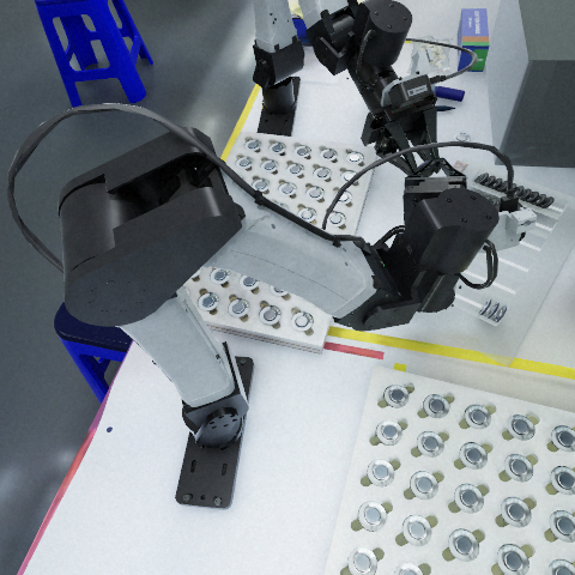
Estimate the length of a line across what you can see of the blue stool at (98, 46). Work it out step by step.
Actual size ~ 42.2 cm
Edges: (55, 62), (138, 32)
Size in the image = sqrt((138 - 55)**2 + (62 - 32)**2) = 88 px
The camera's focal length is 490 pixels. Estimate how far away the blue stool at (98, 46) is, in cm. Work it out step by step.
Distance from the camera = focal length * actual size / size in the image = 490 * 42.2 / 88 = 235.0 cm
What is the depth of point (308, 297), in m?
0.427
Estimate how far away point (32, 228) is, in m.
1.953
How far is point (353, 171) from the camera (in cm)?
86.5
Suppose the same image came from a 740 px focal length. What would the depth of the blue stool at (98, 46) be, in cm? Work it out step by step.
Distance from the camera = focal length * actual size / size in the image = 740 * 42.2 / 88 = 354.9 cm
